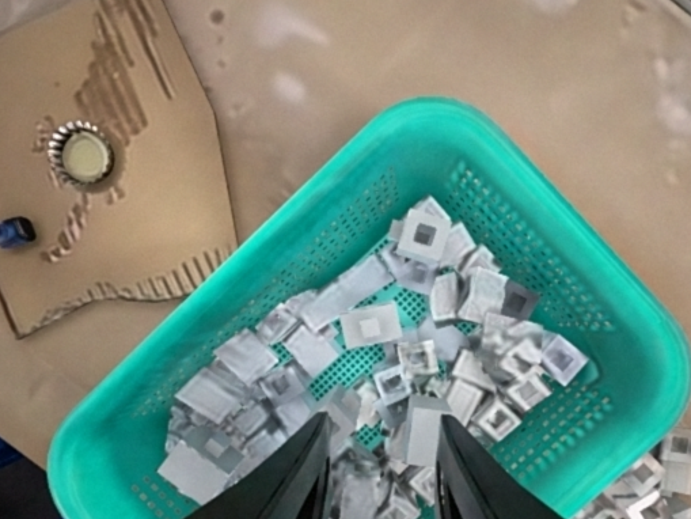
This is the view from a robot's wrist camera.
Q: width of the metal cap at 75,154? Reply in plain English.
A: The breadth of the metal cap at 75,154 is about 3.2 centimeters.
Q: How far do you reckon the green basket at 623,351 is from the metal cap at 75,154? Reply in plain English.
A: The estimated distance from the metal cap at 75,154 to the green basket at 623,351 is 27.6 centimeters.
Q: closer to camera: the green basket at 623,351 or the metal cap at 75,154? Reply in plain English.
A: Between the green basket at 623,351 and the metal cap at 75,154, the one more in the foreground is the green basket.
